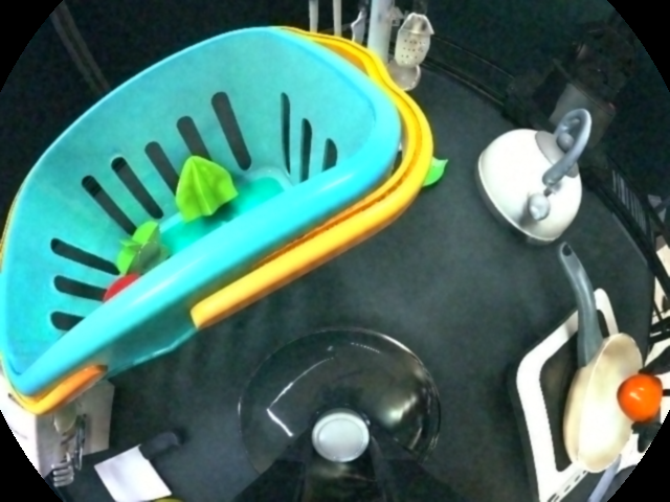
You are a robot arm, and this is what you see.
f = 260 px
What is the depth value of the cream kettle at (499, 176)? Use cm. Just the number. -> 19.2
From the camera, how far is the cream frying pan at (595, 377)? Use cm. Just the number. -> 11.6
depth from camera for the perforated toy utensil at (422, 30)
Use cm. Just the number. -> 14.7
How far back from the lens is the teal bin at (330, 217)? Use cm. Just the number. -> 6.9
